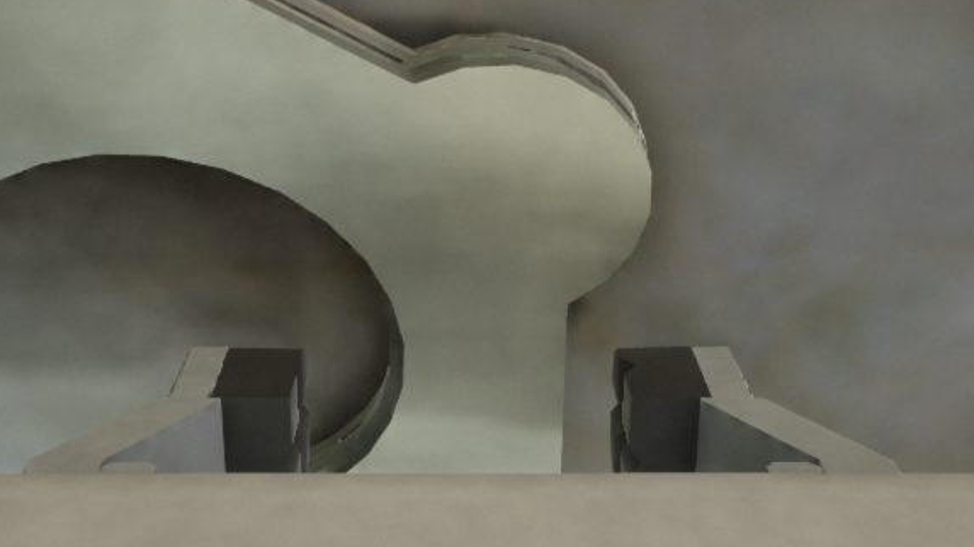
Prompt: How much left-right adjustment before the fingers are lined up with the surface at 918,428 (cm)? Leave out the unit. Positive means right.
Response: 6.9

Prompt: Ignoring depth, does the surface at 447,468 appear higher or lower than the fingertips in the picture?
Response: Lower

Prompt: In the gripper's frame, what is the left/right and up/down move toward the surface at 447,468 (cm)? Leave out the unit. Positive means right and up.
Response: [-0.2, -1.5]

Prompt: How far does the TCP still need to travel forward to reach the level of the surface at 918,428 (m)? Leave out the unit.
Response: 0.017

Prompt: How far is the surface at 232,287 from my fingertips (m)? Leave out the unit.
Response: 0.035

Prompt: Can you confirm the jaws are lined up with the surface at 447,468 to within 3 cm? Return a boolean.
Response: True

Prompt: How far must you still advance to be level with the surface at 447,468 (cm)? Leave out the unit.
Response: 0.5

